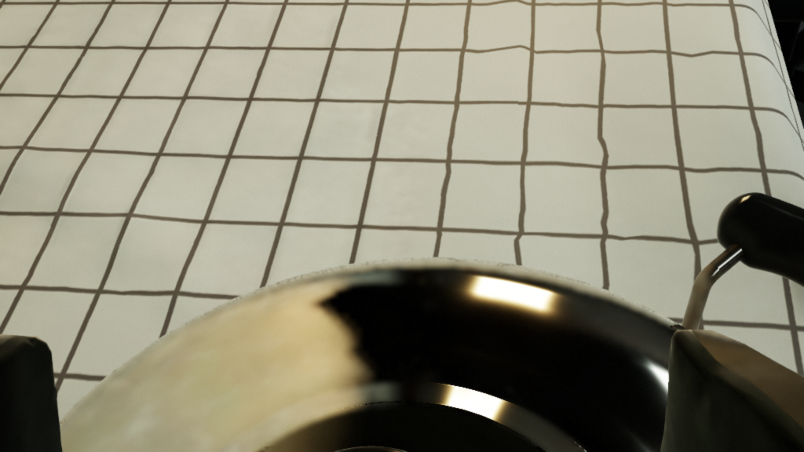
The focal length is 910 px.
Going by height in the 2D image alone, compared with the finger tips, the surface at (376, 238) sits higher.
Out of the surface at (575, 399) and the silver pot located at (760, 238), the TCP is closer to the surface at (575, 399).
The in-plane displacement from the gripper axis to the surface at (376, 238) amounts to 0.7 centimeters left and 10.3 centimeters down.
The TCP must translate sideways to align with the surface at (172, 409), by 4.3 centimeters left.
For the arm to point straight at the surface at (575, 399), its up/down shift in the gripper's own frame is 4.2 centimeters down.
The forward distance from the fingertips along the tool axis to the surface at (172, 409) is 8.1 centimeters.
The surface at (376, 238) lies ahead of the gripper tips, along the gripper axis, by 32.8 centimeters.
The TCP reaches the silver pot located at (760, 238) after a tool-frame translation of 9.4 centimeters right, 2.8 centimeters down and 12.7 centimeters forward.
